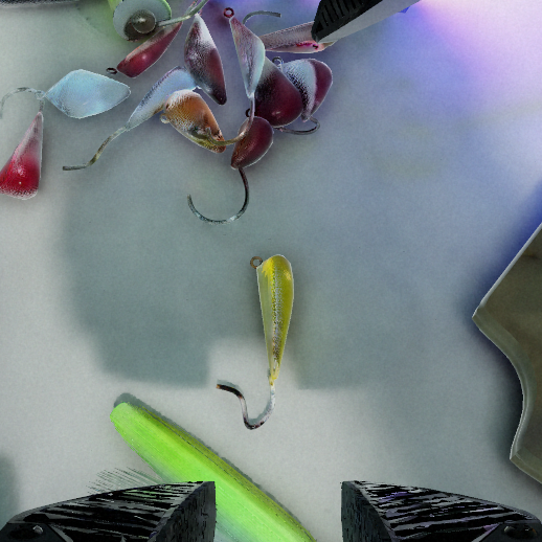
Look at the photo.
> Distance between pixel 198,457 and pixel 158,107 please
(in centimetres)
13.8 cm.
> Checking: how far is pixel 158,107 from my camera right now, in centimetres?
29.6 cm.
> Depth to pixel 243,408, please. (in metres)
0.235 m.
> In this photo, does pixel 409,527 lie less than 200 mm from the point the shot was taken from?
Yes.
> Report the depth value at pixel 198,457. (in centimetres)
22.2 cm.
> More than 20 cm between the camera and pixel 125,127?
Yes.
